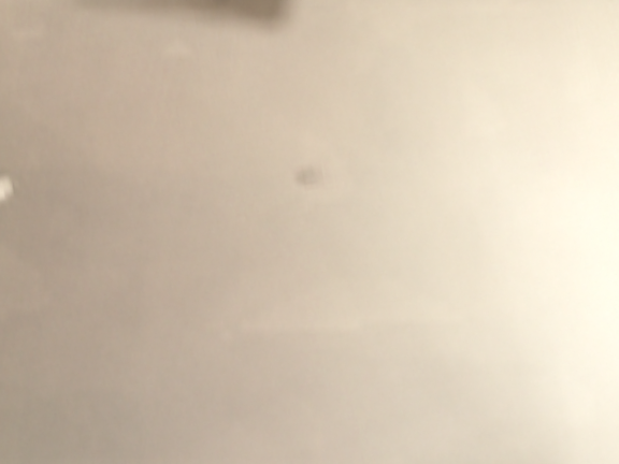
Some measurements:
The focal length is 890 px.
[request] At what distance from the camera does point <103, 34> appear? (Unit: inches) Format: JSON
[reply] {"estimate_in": 4.3}
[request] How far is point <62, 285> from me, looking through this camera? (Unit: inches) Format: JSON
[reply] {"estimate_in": 4.3}
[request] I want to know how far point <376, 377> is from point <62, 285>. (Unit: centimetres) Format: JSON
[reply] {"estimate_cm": 3.9}
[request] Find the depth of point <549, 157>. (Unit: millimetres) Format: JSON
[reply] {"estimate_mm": 108}
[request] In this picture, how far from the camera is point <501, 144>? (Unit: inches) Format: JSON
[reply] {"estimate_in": 4.3}
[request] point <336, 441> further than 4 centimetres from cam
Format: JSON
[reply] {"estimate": true}
